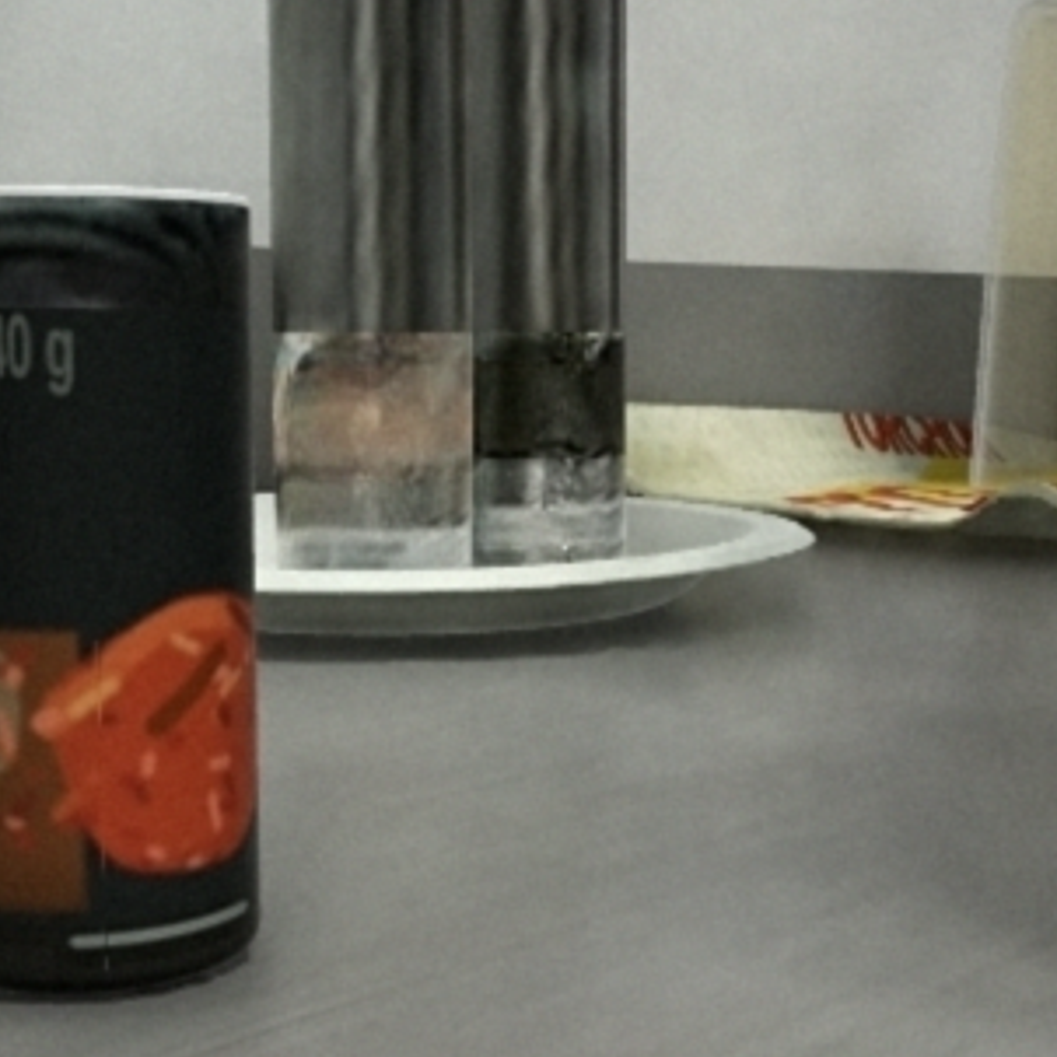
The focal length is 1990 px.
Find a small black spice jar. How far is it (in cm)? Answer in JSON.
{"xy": [127, 659], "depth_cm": 22.1}
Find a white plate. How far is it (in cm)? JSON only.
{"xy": [439, 600], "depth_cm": 46.7}
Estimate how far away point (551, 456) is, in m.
0.56
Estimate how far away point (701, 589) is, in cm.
57.7
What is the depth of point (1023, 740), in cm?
37.0
